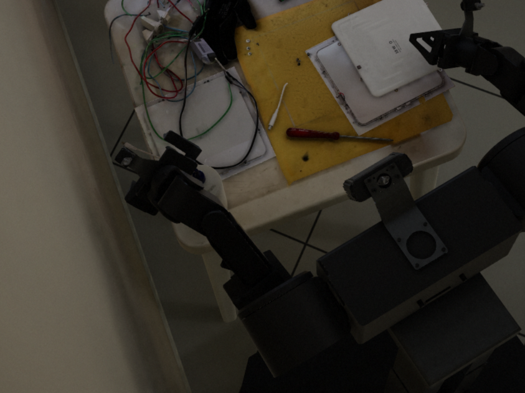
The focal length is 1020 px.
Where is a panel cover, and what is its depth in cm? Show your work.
Location: (372, 28)
Edges: (351, 62), (437, 22)
Size in the image = sqrt((437 - 351)^2 + (62 - 22)^2) = 95 px
Actual size: about 19.5 cm
Distance from the camera = focal length * actual size / size in the image = 1020 * 19.5 / 95 = 209.4 cm
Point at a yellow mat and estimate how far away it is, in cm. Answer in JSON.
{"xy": [273, 56], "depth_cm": 209.0}
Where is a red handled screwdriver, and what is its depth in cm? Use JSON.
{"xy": [309, 134], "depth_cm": 199.7}
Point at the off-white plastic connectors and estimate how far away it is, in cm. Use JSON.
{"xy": [153, 27], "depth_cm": 211.5}
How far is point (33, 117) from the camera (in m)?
1.462
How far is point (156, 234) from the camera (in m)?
2.734
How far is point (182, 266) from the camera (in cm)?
269.2
